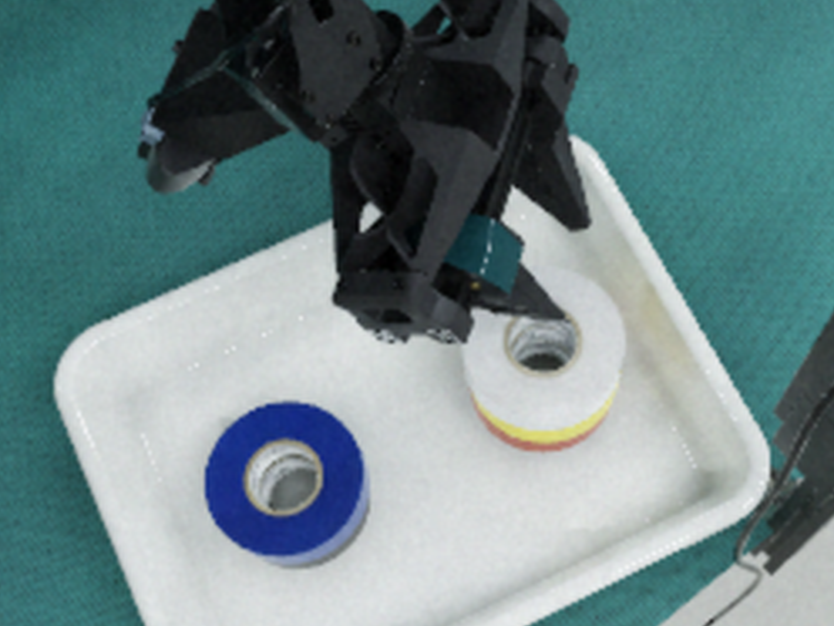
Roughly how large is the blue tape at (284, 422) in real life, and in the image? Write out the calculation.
Real size ≈ 7.6 cm
Edges: (212, 520), (359, 446)
Apparent size = √((359 − 212)² + (520 − 446)²) = 165 px
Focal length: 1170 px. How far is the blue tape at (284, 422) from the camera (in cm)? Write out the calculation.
Depth = focal length × real size / apparent size = 1170 × 7.6 / 165 = 53.9 cm
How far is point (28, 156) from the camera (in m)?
0.647
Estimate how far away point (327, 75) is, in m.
0.379
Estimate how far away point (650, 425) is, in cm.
58.9
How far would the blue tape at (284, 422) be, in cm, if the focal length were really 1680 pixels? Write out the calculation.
Depth = focal length × real size / apparent size = 1680 × 7.6 / 165 = 77.4 cm
